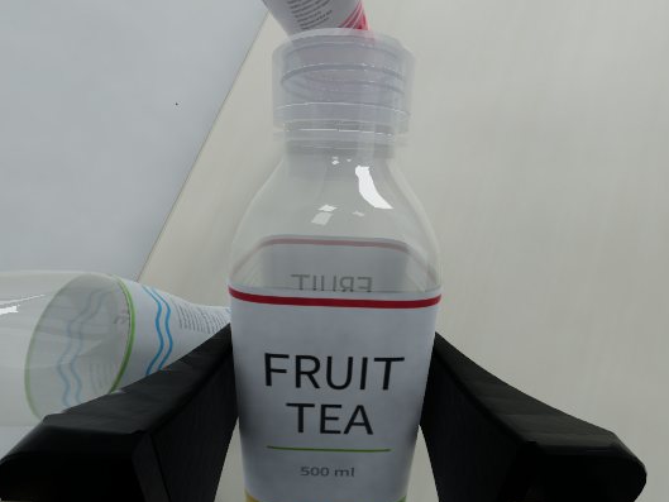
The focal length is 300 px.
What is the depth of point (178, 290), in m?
0.31
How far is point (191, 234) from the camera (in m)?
0.33
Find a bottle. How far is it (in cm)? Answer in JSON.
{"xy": [352, 288], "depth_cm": 7.1}
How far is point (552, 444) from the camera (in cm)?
5.1
